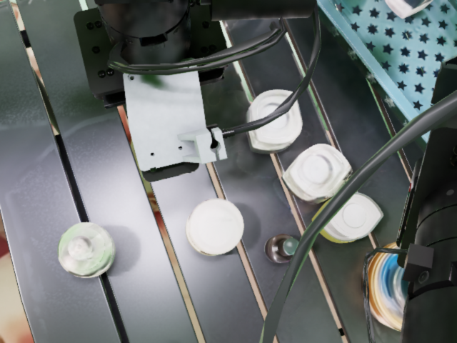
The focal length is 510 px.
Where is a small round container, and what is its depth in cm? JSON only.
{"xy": [105, 266], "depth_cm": 43.4}
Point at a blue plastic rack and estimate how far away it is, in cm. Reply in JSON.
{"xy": [368, 58], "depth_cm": 46.4}
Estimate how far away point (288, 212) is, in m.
0.508
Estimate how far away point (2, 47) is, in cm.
50.1
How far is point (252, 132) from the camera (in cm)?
49.2
